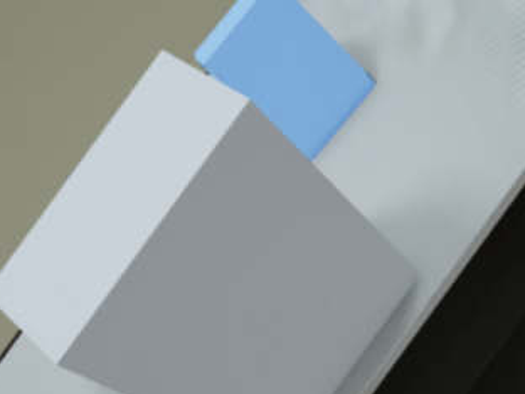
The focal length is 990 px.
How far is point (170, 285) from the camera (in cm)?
63.8
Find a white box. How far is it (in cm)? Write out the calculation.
Location: (165, 231)
Edge pixels: (122, 393), (299, 150)
Size in pixels = √((299 - 122)² + (393 - 150)²) = 301 px
Actual size ≈ 20.0 cm
Depth = focal length × actual size / size in pixels = 990 × 20.0 / 301 = 65.8 cm
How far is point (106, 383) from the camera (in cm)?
64.3
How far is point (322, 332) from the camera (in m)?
0.78
